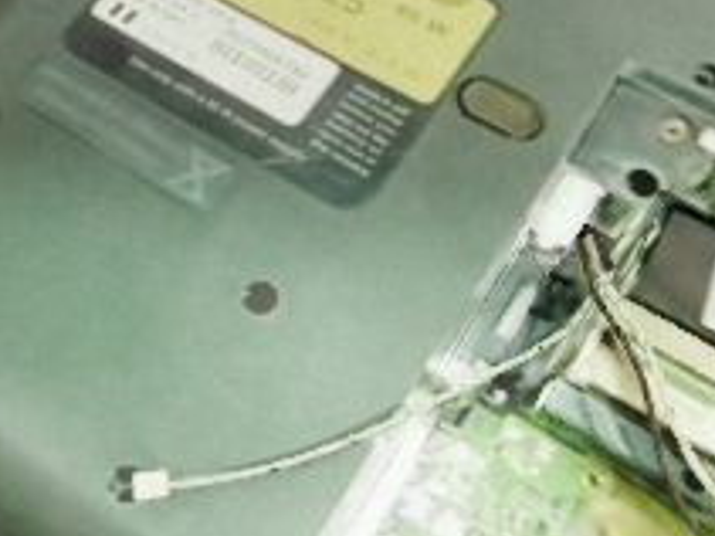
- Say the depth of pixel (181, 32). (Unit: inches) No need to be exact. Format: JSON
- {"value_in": 5}
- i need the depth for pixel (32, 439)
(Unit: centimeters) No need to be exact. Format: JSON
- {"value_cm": 10}
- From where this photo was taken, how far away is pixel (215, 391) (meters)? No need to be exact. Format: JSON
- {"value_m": 0.10}
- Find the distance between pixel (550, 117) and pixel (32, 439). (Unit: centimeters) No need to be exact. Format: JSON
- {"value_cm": 11}
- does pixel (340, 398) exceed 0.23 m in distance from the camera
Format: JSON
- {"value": false}
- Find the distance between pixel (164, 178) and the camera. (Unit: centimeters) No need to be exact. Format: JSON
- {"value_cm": 12}
